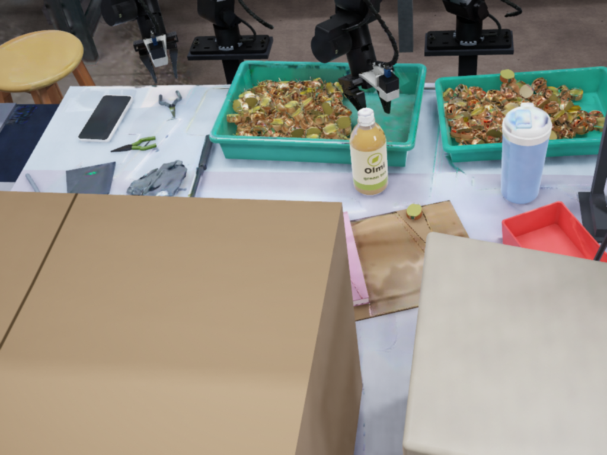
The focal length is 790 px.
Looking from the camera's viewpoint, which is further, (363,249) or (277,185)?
(277,185)

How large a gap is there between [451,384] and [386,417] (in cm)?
40.6

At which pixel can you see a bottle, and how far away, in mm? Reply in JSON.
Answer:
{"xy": [374, 178], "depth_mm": 1545}

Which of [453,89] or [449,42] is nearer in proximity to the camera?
[453,89]

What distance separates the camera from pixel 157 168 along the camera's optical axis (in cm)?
170.1

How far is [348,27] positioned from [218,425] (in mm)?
960

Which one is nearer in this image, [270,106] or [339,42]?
[339,42]

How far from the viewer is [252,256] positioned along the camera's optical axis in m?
0.93

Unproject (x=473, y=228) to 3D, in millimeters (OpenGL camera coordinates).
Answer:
(322, -3, -1490)

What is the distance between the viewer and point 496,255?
3.177 feet

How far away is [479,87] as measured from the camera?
1719 millimetres

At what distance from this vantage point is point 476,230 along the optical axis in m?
1.49

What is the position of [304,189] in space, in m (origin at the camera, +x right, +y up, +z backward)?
(0.003, 0.078, -1.620)

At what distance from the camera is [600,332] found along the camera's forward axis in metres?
0.87

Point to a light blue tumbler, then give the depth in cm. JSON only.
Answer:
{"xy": [514, 160], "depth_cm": 144.2}

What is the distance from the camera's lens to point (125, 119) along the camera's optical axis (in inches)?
73.22

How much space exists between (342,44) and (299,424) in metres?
0.93

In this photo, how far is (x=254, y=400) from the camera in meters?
0.79

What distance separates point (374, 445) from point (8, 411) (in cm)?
58.4
